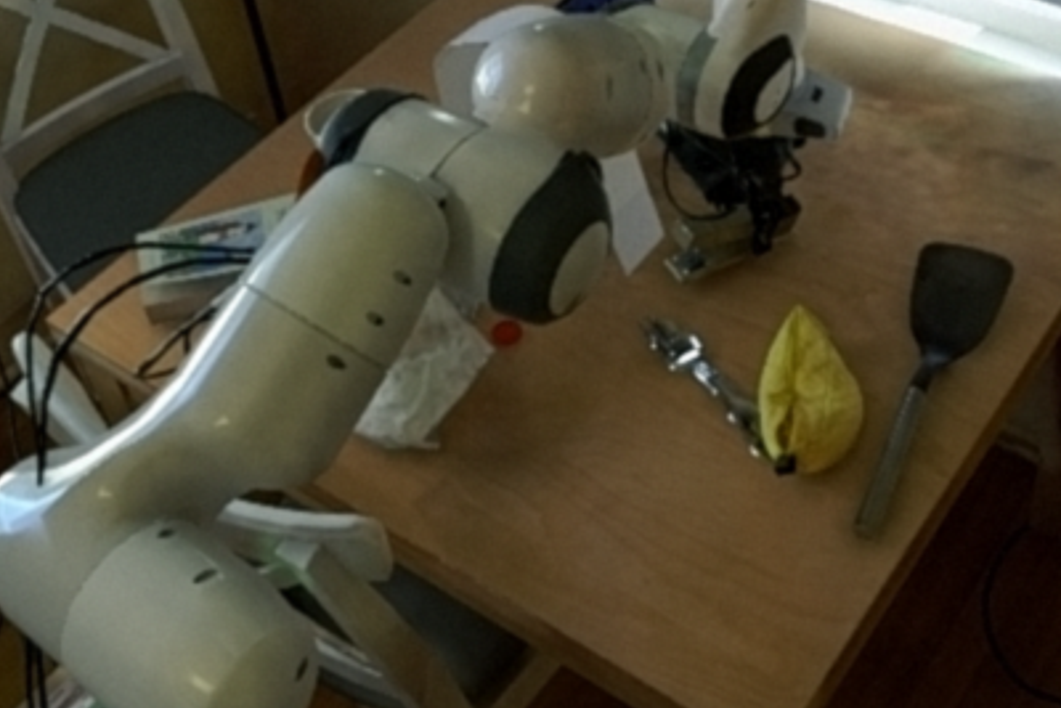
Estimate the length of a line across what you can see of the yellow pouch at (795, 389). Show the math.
Actual span ≈ 9.1 cm
Edge pixels: (758, 393), (856, 384)
Apparent span = √((856 − 758)² + (393 − 384)²) = 98 px
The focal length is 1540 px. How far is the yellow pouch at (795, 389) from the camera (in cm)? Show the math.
Depth = focal length × actual span ÷ apparent span = 1540 × 9.1 ÷ 98 = 143.0 cm
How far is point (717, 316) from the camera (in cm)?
155.5
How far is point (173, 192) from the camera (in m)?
2.168
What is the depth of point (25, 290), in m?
2.587
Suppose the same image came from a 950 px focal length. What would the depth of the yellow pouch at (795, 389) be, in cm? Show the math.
Depth = focal length × actual span ÷ apparent span = 950 × 9.1 ÷ 98 = 88.2 cm
